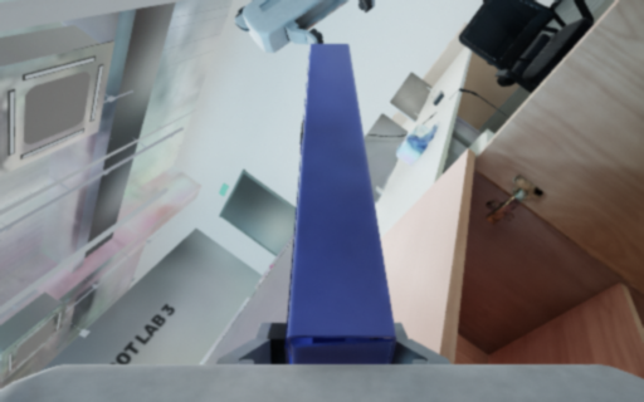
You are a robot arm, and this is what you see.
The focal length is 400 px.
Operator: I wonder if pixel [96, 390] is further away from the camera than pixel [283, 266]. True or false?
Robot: false
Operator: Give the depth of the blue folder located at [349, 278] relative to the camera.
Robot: 0.157 m, roughly.
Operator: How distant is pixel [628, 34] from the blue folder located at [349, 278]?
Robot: I'd say 0.766 m.
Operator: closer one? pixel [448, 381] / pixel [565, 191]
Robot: Pixel [448, 381].
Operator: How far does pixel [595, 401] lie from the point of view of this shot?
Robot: Somewhere near 0.114 m.
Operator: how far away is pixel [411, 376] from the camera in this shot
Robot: Maybe 0.124 m.
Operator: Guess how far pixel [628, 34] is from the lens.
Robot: Estimated at 0.657 m.
